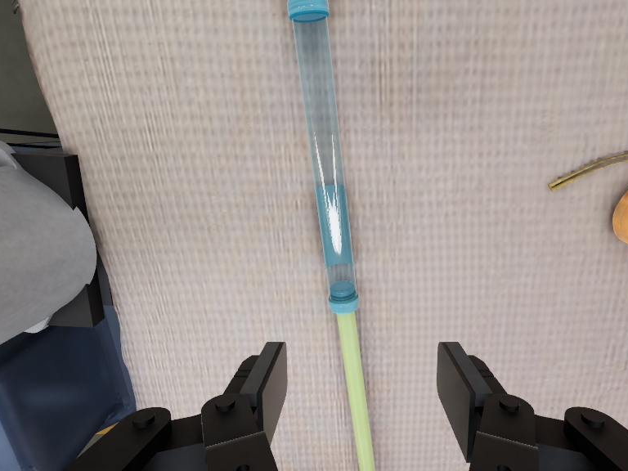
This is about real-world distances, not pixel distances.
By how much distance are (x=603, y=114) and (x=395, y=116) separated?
0.187 metres

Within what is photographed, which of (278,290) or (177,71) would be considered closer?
(177,71)

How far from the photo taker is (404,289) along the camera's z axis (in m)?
0.377

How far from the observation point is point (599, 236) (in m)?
0.342

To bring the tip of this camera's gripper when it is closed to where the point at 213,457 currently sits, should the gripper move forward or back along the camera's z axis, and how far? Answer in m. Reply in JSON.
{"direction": "back", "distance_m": 0.065}

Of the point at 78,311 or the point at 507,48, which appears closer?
the point at 507,48

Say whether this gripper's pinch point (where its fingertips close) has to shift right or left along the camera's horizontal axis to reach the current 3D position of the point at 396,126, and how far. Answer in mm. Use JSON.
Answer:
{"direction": "right", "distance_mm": 57}

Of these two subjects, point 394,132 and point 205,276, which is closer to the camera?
point 394,132

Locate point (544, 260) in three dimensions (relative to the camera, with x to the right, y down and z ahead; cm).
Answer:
(23.3, 2.5, 35.5)

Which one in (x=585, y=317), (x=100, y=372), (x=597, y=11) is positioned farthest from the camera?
(x=100, y=372)

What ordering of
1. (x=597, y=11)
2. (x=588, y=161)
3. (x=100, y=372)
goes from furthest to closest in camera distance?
(x=100, y=372), (x=588, y=161), (x=597, y=11)

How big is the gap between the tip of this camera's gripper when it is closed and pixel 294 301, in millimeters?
255

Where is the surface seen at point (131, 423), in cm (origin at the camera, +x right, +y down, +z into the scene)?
(-4.4, 4.6, 9.6)

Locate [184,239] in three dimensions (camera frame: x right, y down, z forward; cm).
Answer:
(-12.5, 0.4, 38.0)

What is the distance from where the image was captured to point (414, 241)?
1.182 ft

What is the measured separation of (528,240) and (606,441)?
31.1cm

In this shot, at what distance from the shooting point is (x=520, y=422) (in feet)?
0.284

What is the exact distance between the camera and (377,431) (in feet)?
1.435

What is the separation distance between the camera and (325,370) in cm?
41.6

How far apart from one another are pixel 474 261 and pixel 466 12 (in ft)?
0.731

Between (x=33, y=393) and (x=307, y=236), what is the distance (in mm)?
396

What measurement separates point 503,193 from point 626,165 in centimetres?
11.5

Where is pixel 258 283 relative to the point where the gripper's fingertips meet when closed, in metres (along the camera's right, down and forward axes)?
(-0.074, -0.001, 0.248)

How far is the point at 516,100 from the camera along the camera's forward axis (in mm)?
312

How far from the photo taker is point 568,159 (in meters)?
0.323

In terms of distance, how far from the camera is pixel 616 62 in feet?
0.967

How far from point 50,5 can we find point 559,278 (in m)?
0.520
